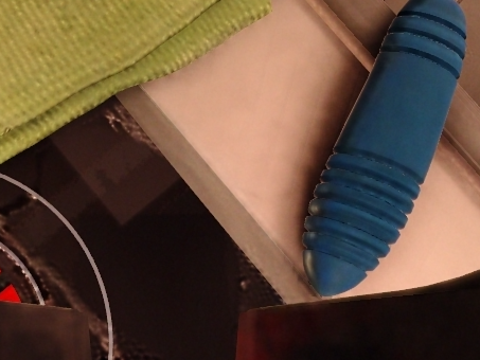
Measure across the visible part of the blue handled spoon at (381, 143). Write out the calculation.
Physical size ≈ 2.2 cm
Opposite edges: (343, 126), (430, 165)
Size in the image = √((430 - 343)² + (165 - 126)²) = 95 px
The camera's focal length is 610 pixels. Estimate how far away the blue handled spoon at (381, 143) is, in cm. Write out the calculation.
Distance from the camera = focal length × physical size / size in the image = 610 × 2.2 / 95 = 14.1 cm
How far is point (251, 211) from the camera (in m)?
0.158
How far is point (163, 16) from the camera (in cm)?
15.3
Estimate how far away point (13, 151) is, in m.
0.151
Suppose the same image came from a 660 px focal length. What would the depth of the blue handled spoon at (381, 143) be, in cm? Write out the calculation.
Distance from the camera = focal length × physical size / size in the image = 660 × 2.2 / 95 = 15.3 cm
